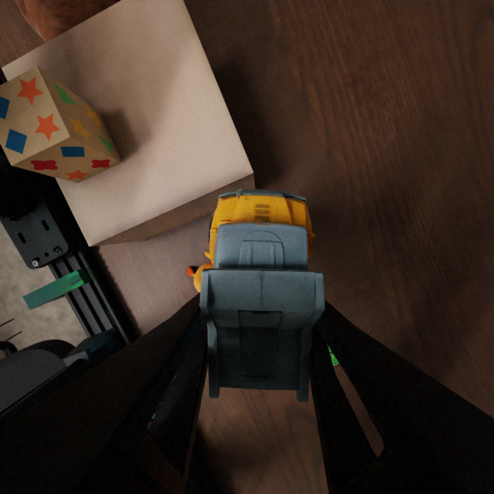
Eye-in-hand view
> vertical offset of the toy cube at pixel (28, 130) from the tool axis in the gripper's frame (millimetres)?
up 77 millimetres
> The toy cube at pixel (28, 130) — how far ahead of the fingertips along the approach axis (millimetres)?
approx. 70 millimetres
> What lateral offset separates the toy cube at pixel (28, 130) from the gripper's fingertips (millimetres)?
left 160 millimetres
